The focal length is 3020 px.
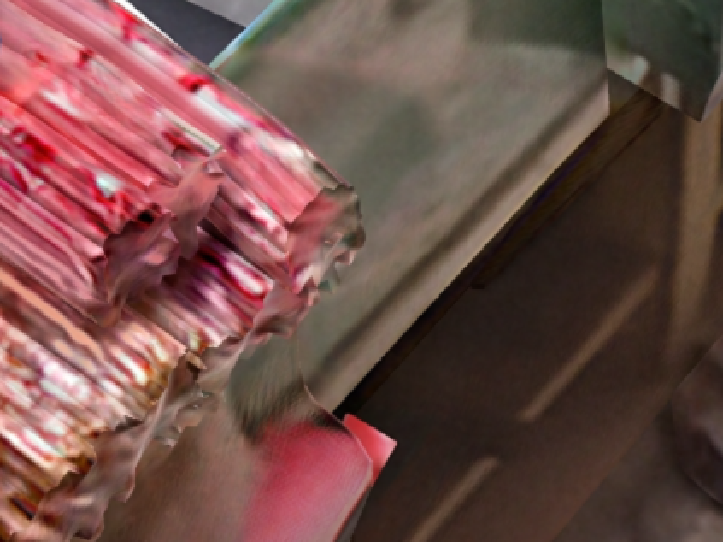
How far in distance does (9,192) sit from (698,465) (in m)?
0.94

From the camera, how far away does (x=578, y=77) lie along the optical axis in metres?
1.56

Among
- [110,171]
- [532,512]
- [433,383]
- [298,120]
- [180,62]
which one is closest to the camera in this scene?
[110,171]

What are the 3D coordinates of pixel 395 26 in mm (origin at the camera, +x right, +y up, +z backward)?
(15, 108, -1340)

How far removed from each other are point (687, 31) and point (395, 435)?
271mm

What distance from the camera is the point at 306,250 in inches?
44.88

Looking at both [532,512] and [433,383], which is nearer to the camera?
[433,383]

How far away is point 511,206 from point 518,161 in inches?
1.32

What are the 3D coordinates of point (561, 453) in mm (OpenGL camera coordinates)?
(125, -114, -1888)

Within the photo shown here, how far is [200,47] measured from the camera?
153.7cm

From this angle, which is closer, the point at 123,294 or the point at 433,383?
the point at 123,294

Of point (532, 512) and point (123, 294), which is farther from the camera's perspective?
point (532, 512)

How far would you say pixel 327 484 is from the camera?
1451 millimetres

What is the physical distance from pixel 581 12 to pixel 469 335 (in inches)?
8.50

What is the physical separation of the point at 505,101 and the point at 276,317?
1.210ft

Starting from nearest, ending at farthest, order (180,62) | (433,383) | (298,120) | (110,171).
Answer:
1. (110,171)
2. (180,62)
3. (298,120)
4. (433,383)

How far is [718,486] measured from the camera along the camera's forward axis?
1.95m

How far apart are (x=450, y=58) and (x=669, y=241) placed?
18.16 inches

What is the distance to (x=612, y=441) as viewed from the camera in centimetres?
195.7

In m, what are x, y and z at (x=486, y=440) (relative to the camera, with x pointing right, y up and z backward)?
(0.073, -0.099, -1.764)

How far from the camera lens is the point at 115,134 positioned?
1.09 meters

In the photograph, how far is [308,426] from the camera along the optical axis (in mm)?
1428

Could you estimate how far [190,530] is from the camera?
52.46 inches
